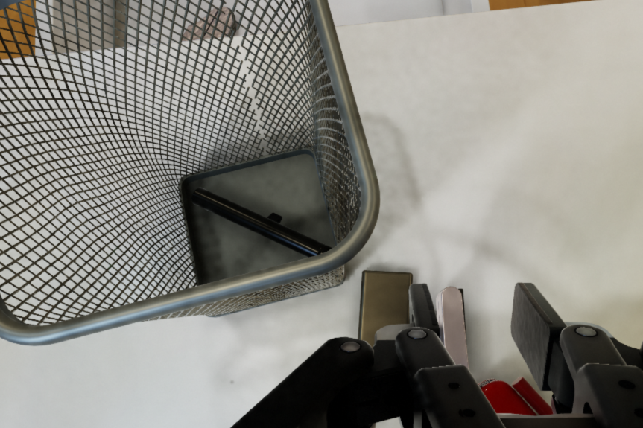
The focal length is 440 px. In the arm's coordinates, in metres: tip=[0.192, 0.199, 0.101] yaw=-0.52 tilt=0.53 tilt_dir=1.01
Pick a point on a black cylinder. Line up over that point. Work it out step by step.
Black cylinder: pixel (303, 242)
Going straight down, the gripper lands at: (456, 312)
Offset right in the picture: about -0.067 m
Offset up in the picture: about 0.033 m
Picture right, in the arm's axes = (cos(yaw), sin(yaw)) = (cos(-0.52), sin(-0.52)) = (0.868, -0.497)
Picture up, in the arm's axes = (-sin(yaw), cos(yaw)) = (0.497, 0.868)
Move = offset right * picture right + offset up * picture up = -0.067 * (0.868, -0.497) + 0.033 * (0.497, 0.868) = (-0.042, 0.062) m
Goal = tip + move = (0.192, 0.199) + (-0.042, 0.062) = (0.150, 0.261) m
Distance to move = sqrt((-0.042)^2 + 0.062^2) = 0.075 m
Lined up to begin with (within 0.02 m)? 0.075 >= 0.02, so no
